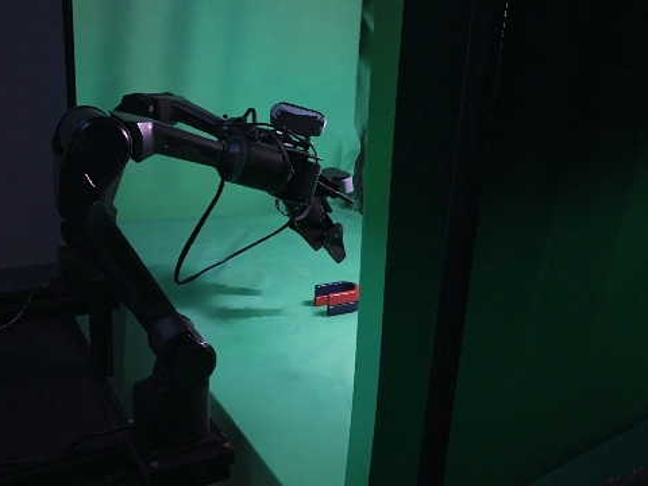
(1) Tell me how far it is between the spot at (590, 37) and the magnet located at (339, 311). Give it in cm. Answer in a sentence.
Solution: The Euclidean distance from the spot at (590, 37) to the magnet located at (339, 311) measures 75.1 centimeters.
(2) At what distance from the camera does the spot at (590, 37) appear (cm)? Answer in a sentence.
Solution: The camera is separated from the spot at (590, 37) by 67.4 centimeters.
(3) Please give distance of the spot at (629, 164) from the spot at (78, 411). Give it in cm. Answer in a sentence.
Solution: The distance separating the spot at (629, 164) and the spot at (78, 411) is roughly 82.5 centimeters.
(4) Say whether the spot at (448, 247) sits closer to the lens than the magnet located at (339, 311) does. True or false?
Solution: true
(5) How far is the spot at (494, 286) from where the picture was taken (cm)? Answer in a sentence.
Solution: The z-distance from the camera to the spot at (494, 286) is 71.2 centimeters.
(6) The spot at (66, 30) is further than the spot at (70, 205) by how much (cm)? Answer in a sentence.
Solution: With the spot at (70, 205) set to zero depth, the spot at (66, 30) sits at 88.6 centimeters.
